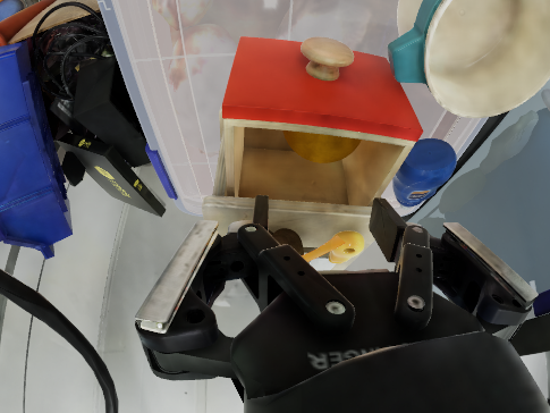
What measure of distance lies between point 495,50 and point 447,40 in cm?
5.3

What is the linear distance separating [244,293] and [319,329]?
1.066 meters

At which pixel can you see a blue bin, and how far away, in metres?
(10, 145), 0.274 metres

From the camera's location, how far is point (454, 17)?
0.525 ft

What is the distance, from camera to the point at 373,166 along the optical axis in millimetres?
209

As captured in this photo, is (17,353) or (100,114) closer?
(100,114)

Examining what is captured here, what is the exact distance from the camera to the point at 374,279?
3.85 inches

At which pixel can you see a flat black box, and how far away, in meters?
[91,157], 0.405 meters

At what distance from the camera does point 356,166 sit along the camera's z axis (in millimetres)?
247

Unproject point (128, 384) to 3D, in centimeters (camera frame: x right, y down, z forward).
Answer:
(-56.3, 67.8, 87.1)

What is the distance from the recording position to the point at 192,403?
2.820 ft

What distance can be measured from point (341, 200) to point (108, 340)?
114.3 centimetres

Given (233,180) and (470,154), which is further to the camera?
(470,154)

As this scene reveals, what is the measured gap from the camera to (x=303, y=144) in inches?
8.10

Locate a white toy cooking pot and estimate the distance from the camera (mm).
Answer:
(463, 13), 155 mm

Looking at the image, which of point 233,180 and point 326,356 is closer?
point 326,356

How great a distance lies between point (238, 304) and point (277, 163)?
901 mm

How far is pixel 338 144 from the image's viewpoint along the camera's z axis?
0.655 feet

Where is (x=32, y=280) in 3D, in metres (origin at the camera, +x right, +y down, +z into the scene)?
(-0.698, 0.209, 0.611)

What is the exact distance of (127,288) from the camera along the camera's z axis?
106.9 cm
